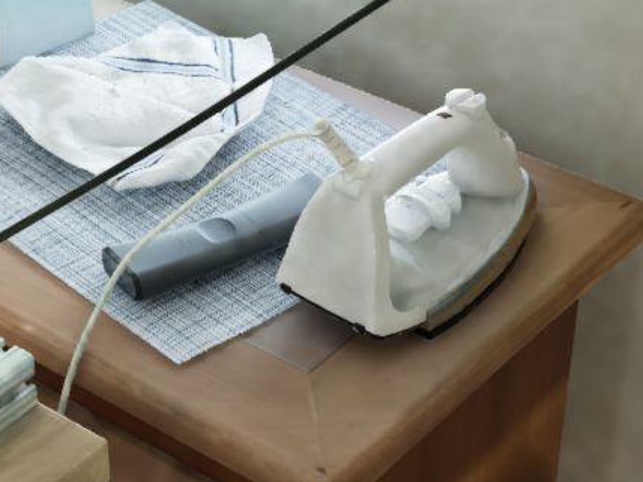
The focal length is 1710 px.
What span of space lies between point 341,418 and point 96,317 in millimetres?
182

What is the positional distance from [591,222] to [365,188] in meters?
0.258

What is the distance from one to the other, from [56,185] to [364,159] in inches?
12.47

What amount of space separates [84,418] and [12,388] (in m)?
0.313

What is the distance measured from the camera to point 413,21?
5.008 feet

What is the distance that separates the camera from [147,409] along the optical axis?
1160mm

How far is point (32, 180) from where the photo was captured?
1.369 m

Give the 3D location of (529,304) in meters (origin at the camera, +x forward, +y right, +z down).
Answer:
(1.241, 0.150, 0.046)

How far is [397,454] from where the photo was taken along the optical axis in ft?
3.722

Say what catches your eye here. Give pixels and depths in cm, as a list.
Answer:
- white clothes iron [439,247]: 121.9 cm
- iron power cord [290,135]: 112.5 cm

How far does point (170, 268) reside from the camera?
123.1 cm

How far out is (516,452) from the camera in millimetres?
1408

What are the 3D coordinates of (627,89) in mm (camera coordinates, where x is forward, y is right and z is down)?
(1414, 250, -124)

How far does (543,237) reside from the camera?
130.9cm

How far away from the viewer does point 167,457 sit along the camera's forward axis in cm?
124.0
